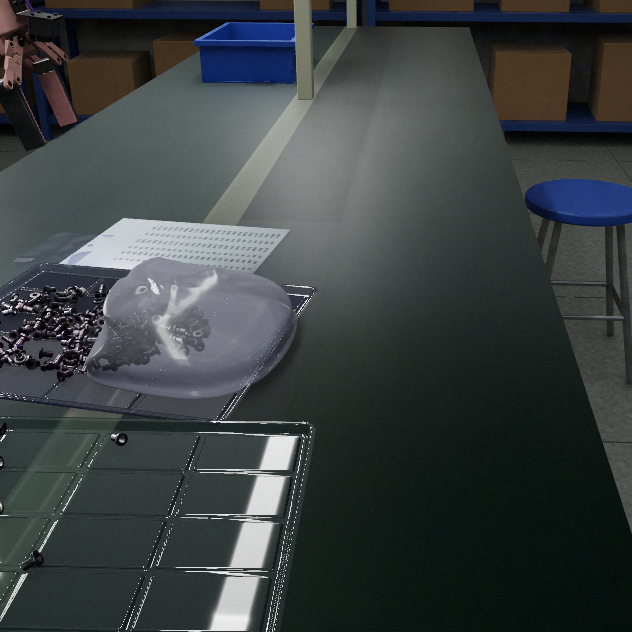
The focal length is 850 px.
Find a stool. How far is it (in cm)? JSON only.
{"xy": [594, 207], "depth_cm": 202.9}
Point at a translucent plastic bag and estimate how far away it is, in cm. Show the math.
Position in the image: (156, 324)
Edges: (101, 317), (288, 348)
Span in pixels = √((288 - 101)² + (348 - 317)²) = 190 px
Actual span ≈ 14.9 cm
Depth = focal length × actual span / span in pixels = 850 × 14.9 / 190 = 66.7 cm
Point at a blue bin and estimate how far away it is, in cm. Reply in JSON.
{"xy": [221, 49], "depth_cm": 182.0}
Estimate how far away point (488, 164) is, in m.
1.265
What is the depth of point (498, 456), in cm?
58.9
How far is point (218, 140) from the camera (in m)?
1.393
